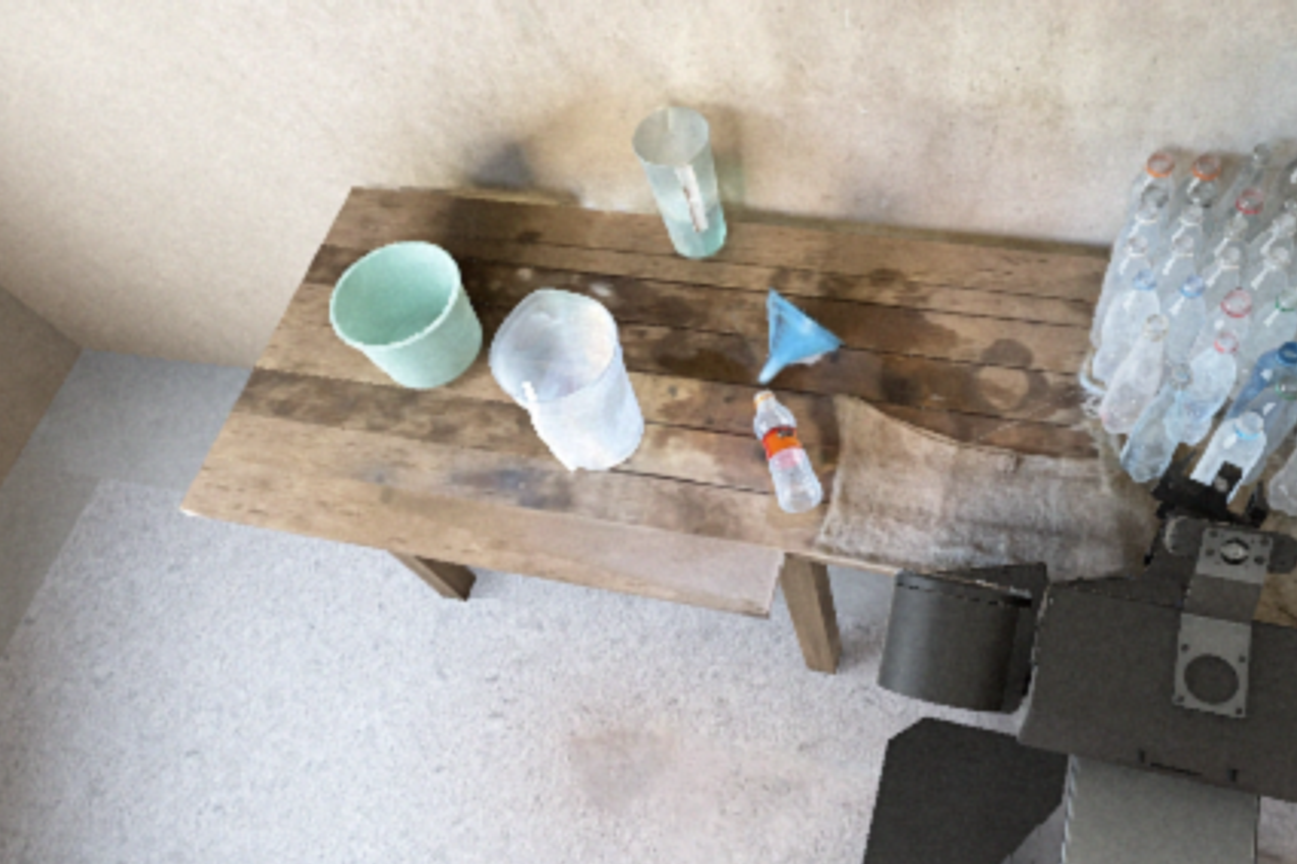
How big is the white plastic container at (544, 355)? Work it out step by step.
True span ≈ 27.6 cm
Opposite edges: (518, 303), (634, 450)
Apparent span = √((634 − 518)² + (450 − 303)²) = 187 px
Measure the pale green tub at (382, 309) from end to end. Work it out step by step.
True span ≈ 24.0 cm
Opposite edges: (358, 259), (466, 367)
Apparent span = √((466 − 358)² + (367 − 259)²) = 153 px
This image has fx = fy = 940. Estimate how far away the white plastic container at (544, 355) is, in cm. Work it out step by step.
Distance = focal length × true span / apparent span = 940 × 27.6 / 187 = 138.7 cm
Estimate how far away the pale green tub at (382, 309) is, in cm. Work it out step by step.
Distance = focal length × true span / apparent span = 940 × 24.0 / 153 = 147.5 cm
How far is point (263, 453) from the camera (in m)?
1.603
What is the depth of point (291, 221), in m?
2.030
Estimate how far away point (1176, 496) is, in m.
1.206
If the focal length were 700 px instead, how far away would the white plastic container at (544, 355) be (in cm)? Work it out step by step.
Distance = focal length × true span / apparent span = 700 × 27.6 / 187 = 103.3 cm
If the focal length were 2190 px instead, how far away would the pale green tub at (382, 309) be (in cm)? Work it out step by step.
Distance = focal length × true span / apparent span = 2190 × 24.0 / 153 = 343.5 cm
